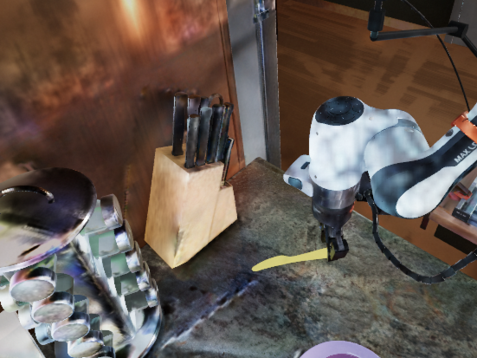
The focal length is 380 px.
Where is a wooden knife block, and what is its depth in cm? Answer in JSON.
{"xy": [192, 201], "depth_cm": 72.2}
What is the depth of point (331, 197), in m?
0.623
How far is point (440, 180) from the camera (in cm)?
49.7
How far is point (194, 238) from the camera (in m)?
0.780
